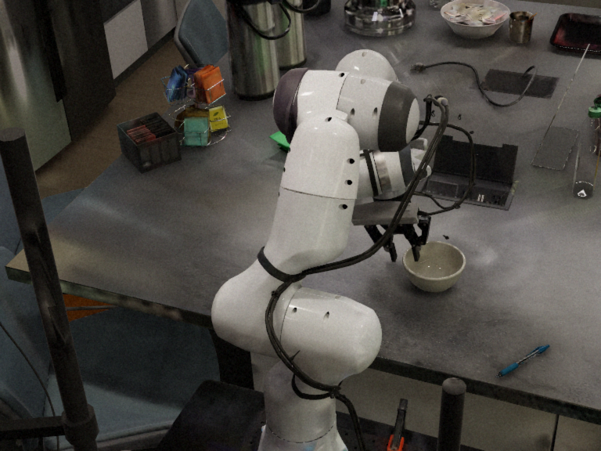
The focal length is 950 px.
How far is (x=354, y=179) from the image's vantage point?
1330 mm

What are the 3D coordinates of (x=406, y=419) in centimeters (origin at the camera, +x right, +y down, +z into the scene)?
(26.9, 49.1, 242.0)

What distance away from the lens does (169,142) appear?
2439 millimetres

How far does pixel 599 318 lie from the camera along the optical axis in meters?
1.921

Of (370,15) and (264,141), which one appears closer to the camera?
(264,141)

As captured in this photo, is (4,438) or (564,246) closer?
(4,438)

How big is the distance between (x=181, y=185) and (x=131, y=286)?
394 millimetres

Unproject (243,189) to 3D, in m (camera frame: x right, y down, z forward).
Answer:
(-0.140, -0.088, 2.360)

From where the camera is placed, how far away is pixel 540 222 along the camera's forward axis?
219.1cm

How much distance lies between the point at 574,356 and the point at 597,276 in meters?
0.258

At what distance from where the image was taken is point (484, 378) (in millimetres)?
1802

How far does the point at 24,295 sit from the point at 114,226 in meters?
0.324

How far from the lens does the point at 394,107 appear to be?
135.6 cm

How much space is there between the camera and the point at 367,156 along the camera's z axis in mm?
1756

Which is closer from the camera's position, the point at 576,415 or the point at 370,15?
the point at 576,415

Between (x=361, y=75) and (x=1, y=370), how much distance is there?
1.174 meters

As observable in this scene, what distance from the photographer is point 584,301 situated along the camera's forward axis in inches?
77.30
